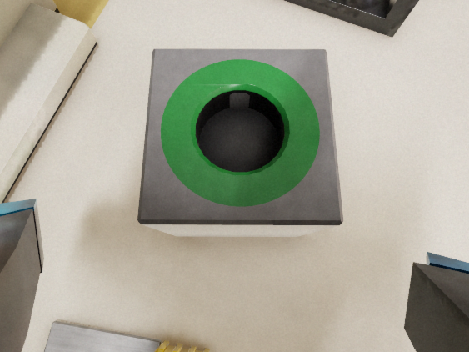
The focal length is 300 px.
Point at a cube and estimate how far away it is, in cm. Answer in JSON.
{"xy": [228, 160], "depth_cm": 12.1}
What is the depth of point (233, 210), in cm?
10.0
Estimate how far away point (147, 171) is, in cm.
10.4
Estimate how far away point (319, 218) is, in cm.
9.9
